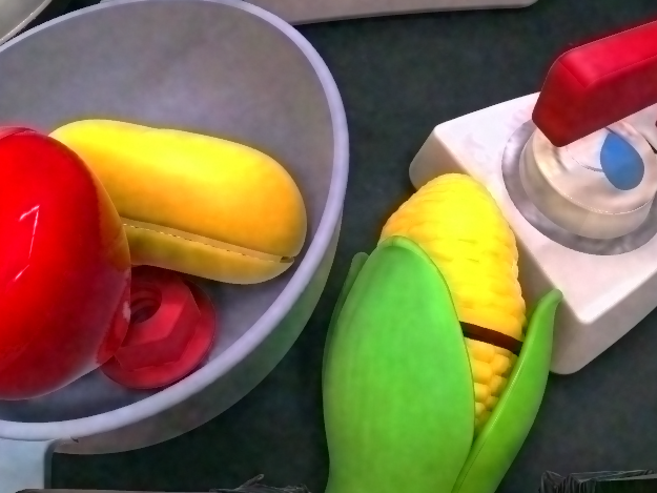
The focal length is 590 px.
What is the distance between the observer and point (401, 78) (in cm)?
20.0

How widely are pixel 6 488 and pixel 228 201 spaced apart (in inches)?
2.94

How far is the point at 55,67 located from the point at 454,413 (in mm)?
145

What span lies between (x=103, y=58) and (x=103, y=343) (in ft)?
0.31

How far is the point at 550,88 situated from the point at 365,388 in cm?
6.7

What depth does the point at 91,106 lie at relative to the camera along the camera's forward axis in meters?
0.17

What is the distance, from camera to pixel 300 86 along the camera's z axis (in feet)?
0.46

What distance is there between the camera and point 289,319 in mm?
105

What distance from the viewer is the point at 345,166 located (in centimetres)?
11.3

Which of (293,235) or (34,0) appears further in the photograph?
(34,0)

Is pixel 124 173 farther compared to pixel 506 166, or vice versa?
pixel 506 166

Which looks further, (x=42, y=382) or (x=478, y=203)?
(x=478, y=203)

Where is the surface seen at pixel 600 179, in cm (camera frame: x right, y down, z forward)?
(6.7, -1.7, 13.3)

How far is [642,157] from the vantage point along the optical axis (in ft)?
0.45

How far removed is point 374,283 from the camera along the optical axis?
0.363ft

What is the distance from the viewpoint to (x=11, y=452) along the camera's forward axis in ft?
0.29

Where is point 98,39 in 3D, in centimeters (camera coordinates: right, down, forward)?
(-6.8, -6.0, 15.6)

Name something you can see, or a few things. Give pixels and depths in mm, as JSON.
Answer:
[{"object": "toy vegetable", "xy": [381, 412], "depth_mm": 102}]
